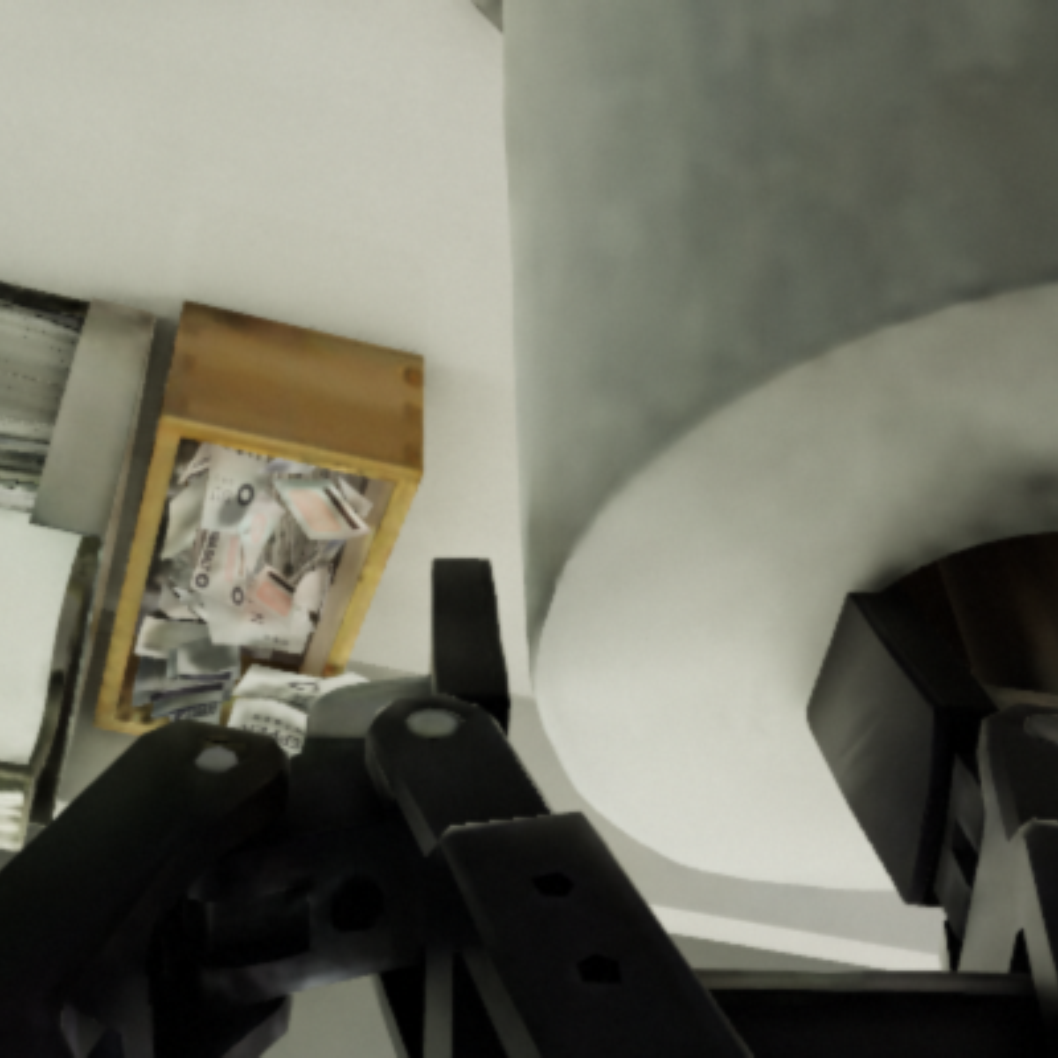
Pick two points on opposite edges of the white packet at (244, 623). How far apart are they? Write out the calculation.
Real size ≈ 4.0 cm
Edge pixels: (206, 617), (308, 634)
Size in the image = √((308 - 206)² + (634 - 617)²) = 103 px
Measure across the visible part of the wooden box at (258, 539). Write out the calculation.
Real size ≈ 8.9 cm
Edge pixels: (137, 512), (385, 567)
Size in the image = √((385 - 137)² + (567 - 512)²) = 254 px
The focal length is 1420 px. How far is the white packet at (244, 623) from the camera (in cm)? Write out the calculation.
Distance from the camera = focal length · real size / size in the image = 1420 · 4.0 / 103 = 55.1 cm
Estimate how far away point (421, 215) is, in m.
0.475
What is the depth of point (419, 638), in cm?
63.6
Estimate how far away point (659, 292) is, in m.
0.158
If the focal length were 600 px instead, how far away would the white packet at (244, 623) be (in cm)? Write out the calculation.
Distance from the camera = focal length · real size / size in the image = 600 · 4.0 / 103 = 23.3 cm
